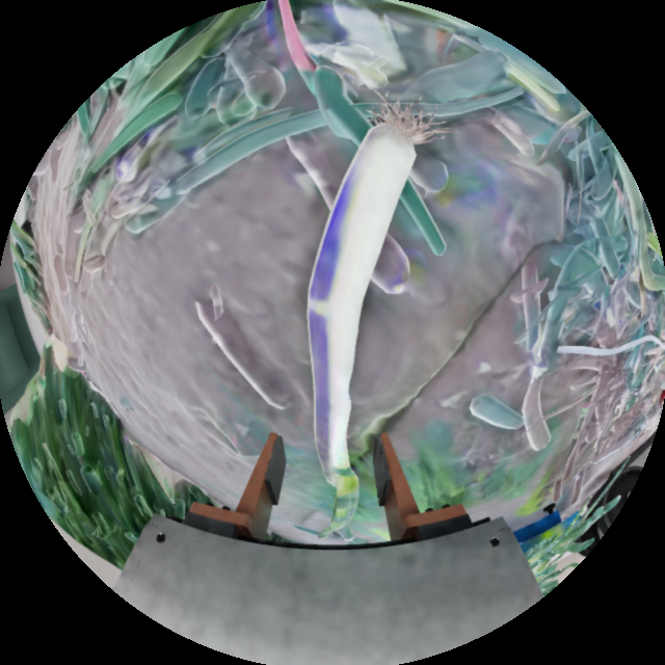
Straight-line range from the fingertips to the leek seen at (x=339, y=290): 9.9 cm.
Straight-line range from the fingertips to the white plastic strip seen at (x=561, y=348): 21.4 cm.
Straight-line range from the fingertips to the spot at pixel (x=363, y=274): 10.9 cm.
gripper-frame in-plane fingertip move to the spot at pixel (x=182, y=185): Left 12.7 cm, up 18.8 cm.
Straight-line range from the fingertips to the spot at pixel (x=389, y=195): 15.2 cm.
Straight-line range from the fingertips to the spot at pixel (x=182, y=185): 23.8 cm.
